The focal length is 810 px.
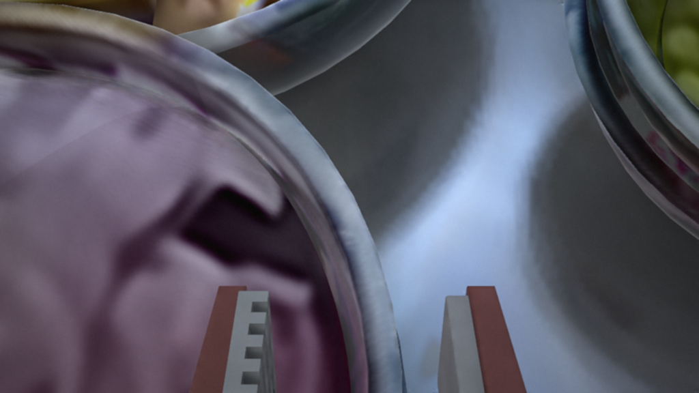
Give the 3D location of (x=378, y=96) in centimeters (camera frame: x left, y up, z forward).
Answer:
(-1.1, 3.7, 29.7)

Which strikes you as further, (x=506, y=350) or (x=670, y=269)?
(x=670, y=269)

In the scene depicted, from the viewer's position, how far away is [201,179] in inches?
6.38

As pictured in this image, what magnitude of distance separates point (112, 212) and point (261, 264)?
0.101 ft

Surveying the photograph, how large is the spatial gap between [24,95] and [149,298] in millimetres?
51

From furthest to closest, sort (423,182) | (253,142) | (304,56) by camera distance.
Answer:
(423,182), (304,56), (253,142)

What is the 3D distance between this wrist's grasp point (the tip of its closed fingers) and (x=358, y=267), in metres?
0.033

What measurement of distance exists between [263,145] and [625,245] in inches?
5.69

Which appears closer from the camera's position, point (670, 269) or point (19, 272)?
point (19, 272)

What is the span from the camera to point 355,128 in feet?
0.957

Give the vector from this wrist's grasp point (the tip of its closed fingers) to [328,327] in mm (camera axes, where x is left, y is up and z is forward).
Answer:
(5, -6, 49)

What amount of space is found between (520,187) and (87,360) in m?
0.179

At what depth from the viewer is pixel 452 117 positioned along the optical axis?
290 millimetres

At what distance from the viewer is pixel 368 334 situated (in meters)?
0.143

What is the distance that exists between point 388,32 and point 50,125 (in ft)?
0.581

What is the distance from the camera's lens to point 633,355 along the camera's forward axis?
0.247 meters

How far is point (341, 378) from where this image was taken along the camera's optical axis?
6.41 inches

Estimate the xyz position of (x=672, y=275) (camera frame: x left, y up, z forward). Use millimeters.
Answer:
(-102, -25, 256)

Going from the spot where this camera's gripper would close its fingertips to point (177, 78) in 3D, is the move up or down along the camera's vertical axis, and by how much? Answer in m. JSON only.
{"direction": "up", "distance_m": 0.045}

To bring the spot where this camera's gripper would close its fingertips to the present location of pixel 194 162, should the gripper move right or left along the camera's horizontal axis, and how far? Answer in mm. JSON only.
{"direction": "left", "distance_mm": 33}

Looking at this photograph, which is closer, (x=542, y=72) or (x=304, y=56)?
(x=304, y=56)

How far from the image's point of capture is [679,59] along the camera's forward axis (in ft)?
0.772

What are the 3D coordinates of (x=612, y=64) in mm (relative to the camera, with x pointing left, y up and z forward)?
(-84, 42, 257)

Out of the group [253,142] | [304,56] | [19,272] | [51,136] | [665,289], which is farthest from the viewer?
[665,289]

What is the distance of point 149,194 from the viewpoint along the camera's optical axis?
0.502ft

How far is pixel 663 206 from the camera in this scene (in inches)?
8.60

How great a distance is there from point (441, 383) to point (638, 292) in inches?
6.34
